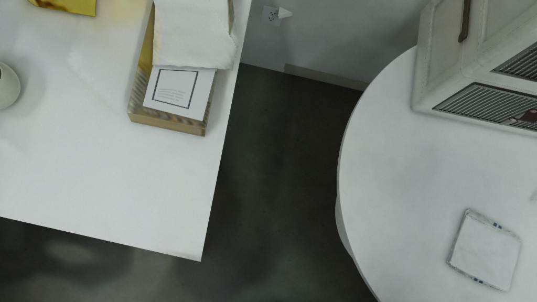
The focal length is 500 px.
Edge to edge, how wide is the white folded towel located at (487, 255), in meters? Digits only.
Answer: 0.17
What distance is the white folded towel located at (487, 255) from the camera at, in meters? Digits only.
Answer: 1.26
